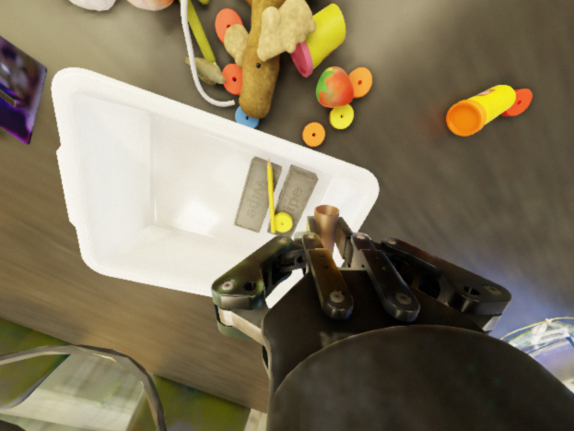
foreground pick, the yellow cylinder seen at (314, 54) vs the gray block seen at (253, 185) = the yellow cylinder
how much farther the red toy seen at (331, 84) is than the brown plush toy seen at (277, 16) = 1.6 in
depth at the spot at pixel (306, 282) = 3.5 in
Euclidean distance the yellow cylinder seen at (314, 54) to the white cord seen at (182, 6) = 5.6 in
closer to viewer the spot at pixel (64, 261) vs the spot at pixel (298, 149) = the spot at pixel (298, 149)
